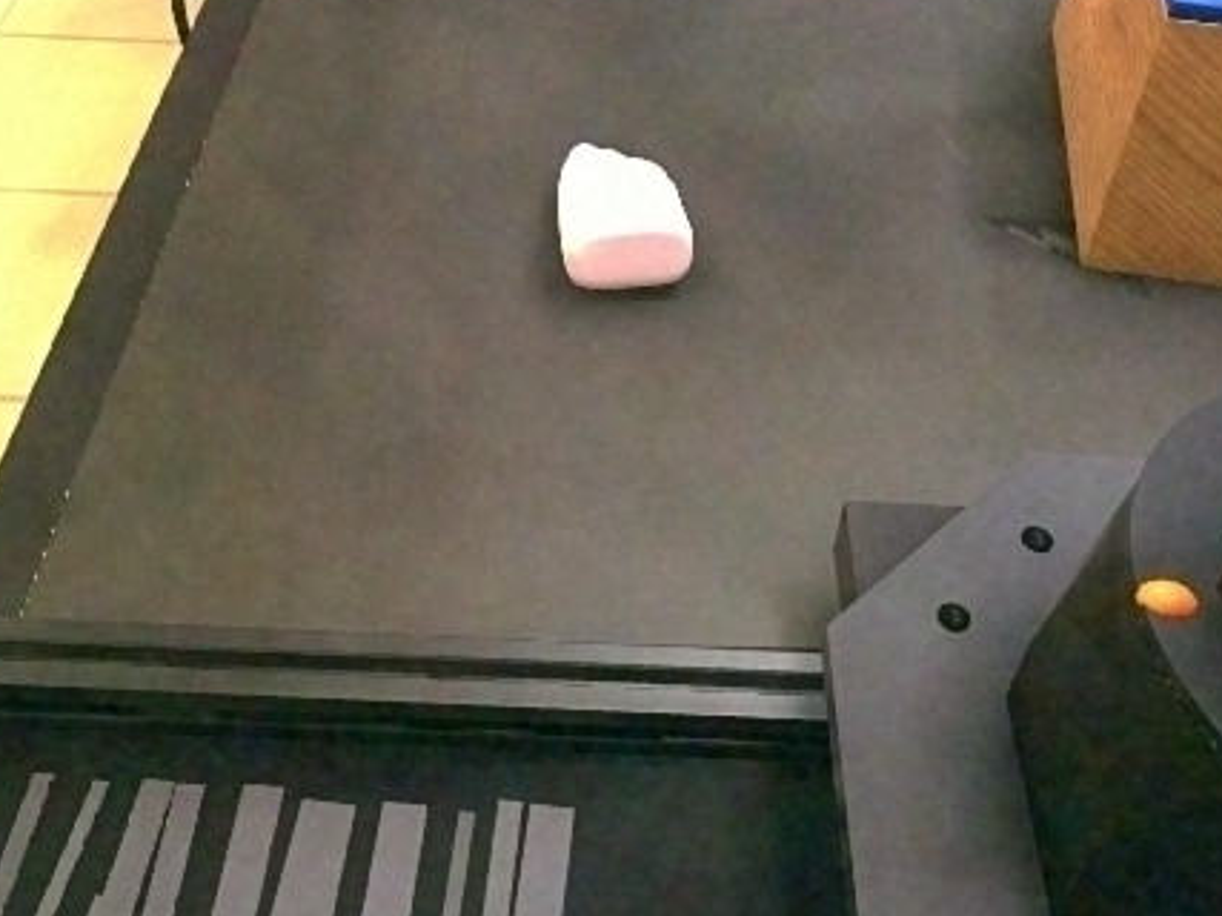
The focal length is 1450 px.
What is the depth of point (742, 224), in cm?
52.2
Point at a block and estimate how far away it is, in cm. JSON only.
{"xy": [1146, 118], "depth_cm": 46.5}
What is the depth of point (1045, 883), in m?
0.295
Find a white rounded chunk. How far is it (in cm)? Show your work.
Position in the image: (639, 236)
Opposite edges: (558, 218), (686, 218)
Size in the image = 686 − 558 = 128 px
True size ≈ 4.3 cm
Depth = focal length × true size / size in the image = 1450 × 4.3 / 128 = 48.7 cm
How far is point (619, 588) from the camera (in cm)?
39.8
